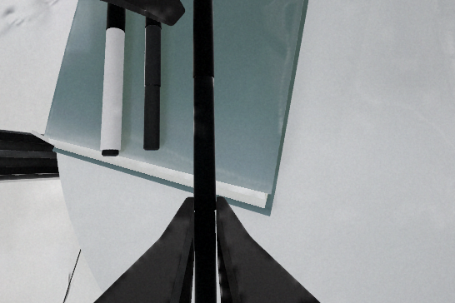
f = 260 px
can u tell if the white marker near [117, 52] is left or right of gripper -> left
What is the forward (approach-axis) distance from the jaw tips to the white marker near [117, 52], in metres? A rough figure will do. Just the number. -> 0.13
